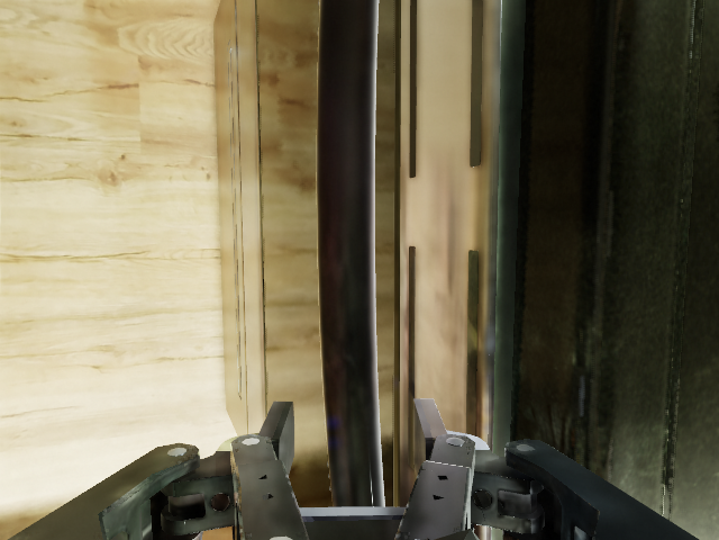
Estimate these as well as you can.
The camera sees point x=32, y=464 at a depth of 91.6 cm.
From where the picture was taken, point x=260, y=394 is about 68.9 cm away.
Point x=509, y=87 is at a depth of 21.4 cm.
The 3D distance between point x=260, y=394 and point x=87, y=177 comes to 53.8 cm.
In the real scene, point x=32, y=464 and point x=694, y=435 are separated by 105.7 cm, point to point.
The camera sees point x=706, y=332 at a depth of 20.7 cm.
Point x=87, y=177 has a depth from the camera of 91.1 cm.
